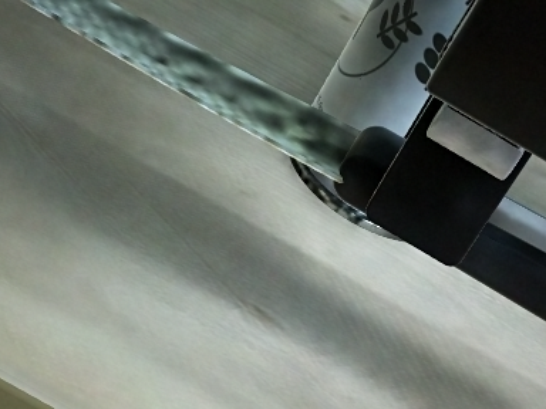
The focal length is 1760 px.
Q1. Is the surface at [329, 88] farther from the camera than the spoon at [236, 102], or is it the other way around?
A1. The surface at [329, 88].

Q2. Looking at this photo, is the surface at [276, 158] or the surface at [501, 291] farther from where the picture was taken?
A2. The surface at [276, 158].

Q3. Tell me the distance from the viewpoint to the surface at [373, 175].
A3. Roughly 351 millimetres.

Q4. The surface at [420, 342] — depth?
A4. Roughly 418 millimetres.

